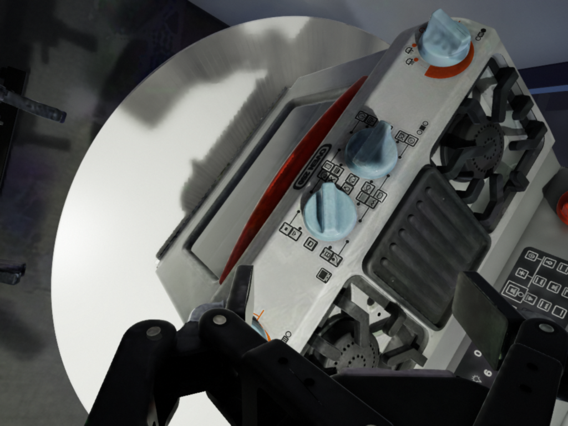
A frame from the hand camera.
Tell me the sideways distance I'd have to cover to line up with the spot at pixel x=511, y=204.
right 19.4 centimetres
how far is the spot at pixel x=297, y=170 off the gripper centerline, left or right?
left 1.7 centimetres
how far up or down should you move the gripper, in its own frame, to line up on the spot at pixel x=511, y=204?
down 3.4 centimetres
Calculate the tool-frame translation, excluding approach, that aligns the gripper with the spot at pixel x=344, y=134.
right 2.0 centimetres, up 3.9 centimetres
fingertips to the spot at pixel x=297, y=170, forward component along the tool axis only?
approx. 19.8 centimetres
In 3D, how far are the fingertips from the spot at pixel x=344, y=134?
approx. 16.7 centimetres
